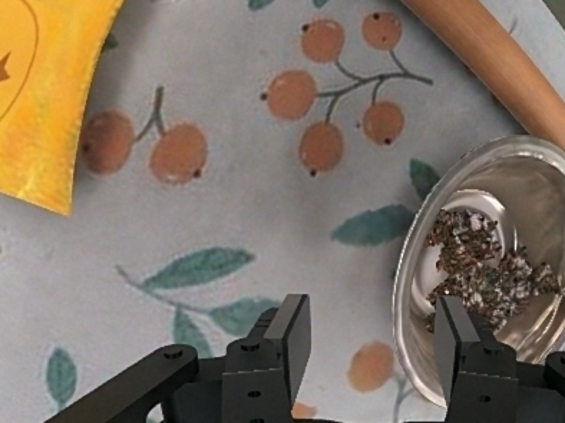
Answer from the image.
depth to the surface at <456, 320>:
4.8 in.
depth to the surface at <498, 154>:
7.2 in.
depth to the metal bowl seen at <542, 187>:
8.4 in.
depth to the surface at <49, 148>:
5.8 in.
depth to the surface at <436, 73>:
8.5 in.
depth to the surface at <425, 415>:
9.9 in.
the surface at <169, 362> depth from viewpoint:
4.2 in.
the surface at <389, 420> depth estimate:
9.5 in.
